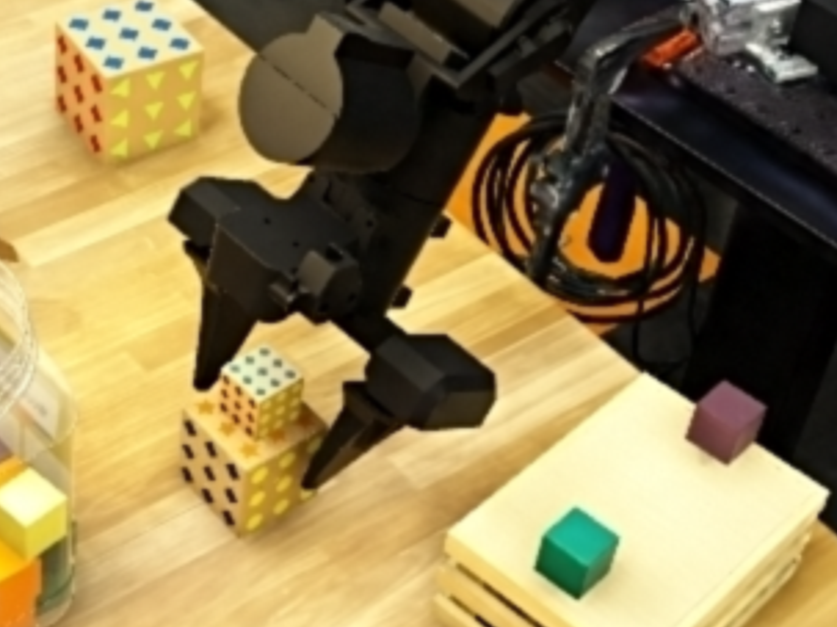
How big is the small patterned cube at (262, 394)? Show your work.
Real size ≈ 4.3 cm
Edge pixels: (230, 362), (291, 422)
Size in pixels = √((291 − 230)² + (422 − 362)²) = 86 px
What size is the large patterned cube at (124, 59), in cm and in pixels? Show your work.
Real size ≈ 9.5 cm
Edge pixels: (109, 6), (150, 151)
Size in pixels = √((150 − 109)² + (151 − 6)²) = 151 px
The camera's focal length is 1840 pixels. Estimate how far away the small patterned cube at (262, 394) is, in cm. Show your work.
Distance from the camera = focal length × real size ÷ size in pixels = 1840 × 4.3 ÷ 86 = 92.0 cm
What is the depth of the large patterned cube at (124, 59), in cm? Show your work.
Distance from the camera = focal length × real size ÷ size in pixels = 1840 × 9.5 ÷ 151 = 115.8 cm
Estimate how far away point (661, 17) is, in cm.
123.9
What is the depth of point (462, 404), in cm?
85.0
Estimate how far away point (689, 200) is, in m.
1.213
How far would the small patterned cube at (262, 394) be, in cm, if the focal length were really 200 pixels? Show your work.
Distance from the camera = focal length × real size ÷ size in pixels = 200 × 4.3 ÷ 86 = 10.0 cm
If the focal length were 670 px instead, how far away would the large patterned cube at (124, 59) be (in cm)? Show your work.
Distance from the camera = focal length × real size ÷ size in pixels = 670 × 9.5 ÷ 151 = 42.2 cm
